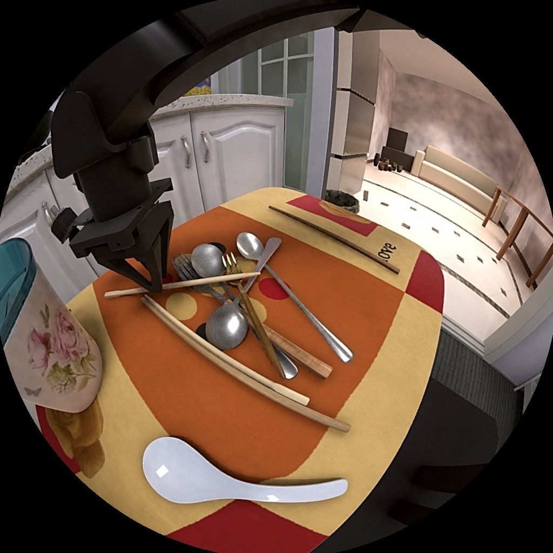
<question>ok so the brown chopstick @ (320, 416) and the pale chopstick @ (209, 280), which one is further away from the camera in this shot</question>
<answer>pale chopstick</answer>
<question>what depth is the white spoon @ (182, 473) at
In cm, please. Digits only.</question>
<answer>8</answer>
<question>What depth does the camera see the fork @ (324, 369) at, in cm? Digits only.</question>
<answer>14</answer>
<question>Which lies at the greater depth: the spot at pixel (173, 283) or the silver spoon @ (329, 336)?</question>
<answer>spot at pixel (173, 283)</answer>
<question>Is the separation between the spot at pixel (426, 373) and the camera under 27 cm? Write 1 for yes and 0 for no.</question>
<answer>1</answer>
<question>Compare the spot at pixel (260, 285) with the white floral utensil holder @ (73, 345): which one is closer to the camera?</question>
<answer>white floral utensil holder @ (73, 345)</answer>
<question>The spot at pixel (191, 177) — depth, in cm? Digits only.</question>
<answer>55</answer>
